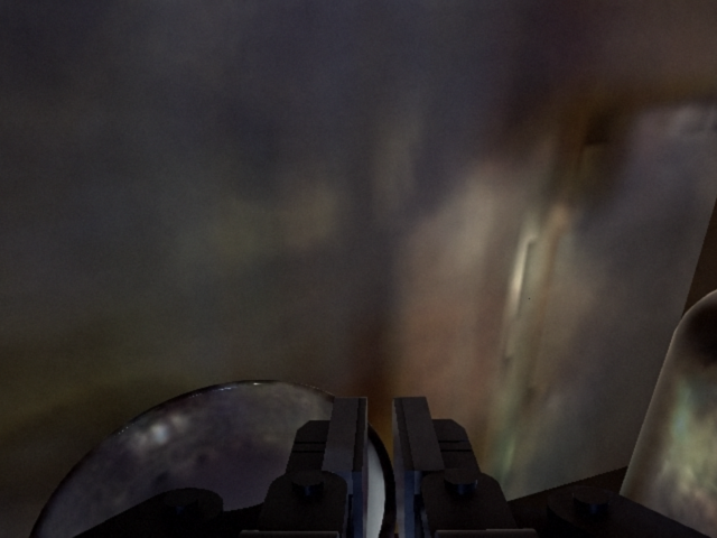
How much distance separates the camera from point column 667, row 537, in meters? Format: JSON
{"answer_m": 0.099}

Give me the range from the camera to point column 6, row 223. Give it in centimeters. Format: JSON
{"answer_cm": 18.6}

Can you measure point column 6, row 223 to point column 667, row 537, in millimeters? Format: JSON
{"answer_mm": 162}

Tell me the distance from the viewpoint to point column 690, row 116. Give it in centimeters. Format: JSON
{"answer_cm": 25.0}

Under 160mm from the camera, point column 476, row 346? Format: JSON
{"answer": false}

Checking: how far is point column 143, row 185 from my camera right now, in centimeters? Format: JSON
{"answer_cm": 19.4}

